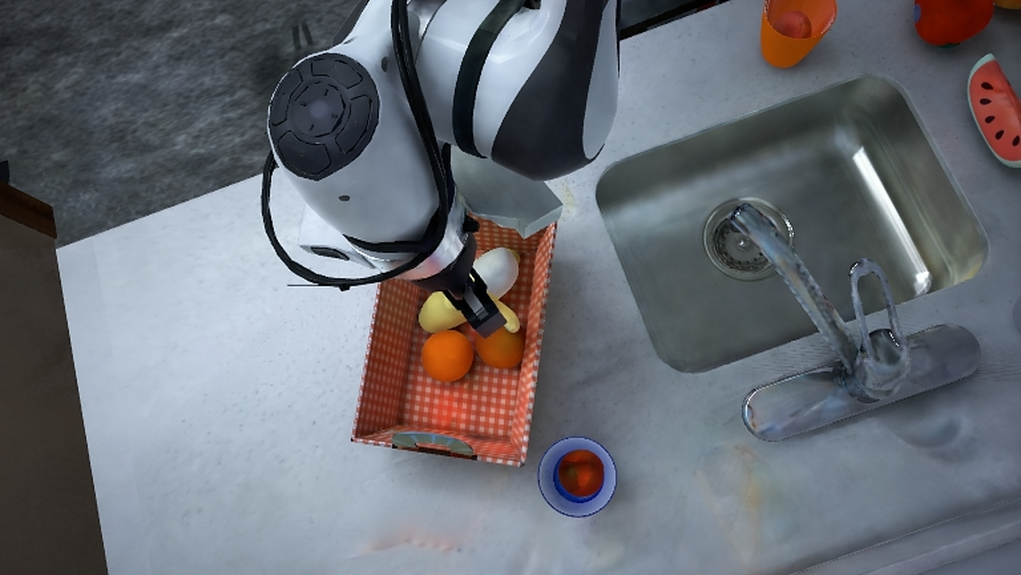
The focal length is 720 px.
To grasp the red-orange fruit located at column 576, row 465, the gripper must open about 4.5 cm.
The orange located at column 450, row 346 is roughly 5.6 cm across.
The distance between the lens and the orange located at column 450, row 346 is 78.3 cm.
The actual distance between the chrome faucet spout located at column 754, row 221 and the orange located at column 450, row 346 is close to 33.6 cm.
